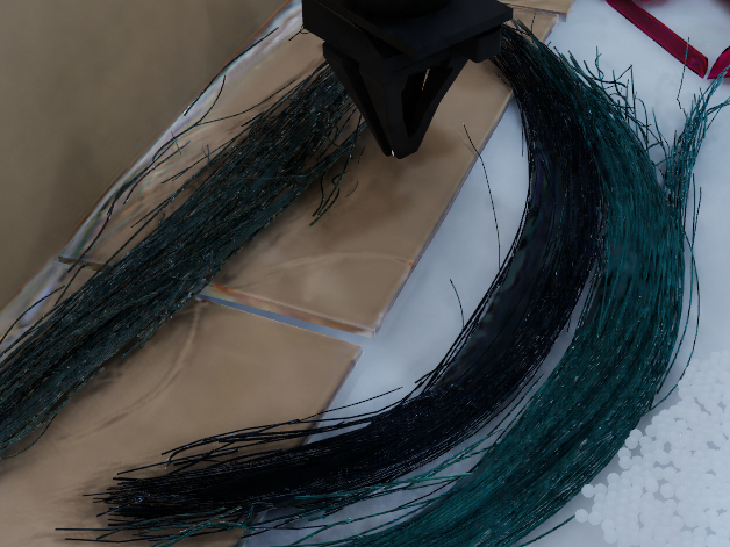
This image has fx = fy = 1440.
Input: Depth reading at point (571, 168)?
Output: About 79.5 centimeters
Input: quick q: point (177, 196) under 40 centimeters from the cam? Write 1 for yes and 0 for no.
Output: 0
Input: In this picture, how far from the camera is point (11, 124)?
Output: About 67.7 centimeters
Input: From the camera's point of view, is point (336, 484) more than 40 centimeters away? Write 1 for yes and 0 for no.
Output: 1
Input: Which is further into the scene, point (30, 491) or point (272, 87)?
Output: Point (272, 87)
